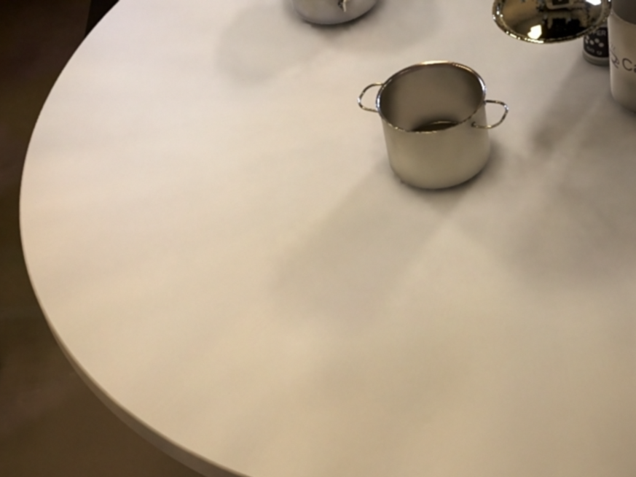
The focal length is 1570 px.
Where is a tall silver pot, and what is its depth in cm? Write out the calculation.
Position in the image: (422, 114)
Edges: (412, 65), (470, 178)
Size in pixels = √((470 - 412)² + (178 - 65)²) = 127 px
Real size ≈ 11.3 cm
Distance = focal length × real size / size in pixels = 1570 × 11.3 / 127 = 139.7 cm
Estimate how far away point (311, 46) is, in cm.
153.4
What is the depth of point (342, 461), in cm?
117.7
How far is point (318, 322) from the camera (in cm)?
127.9
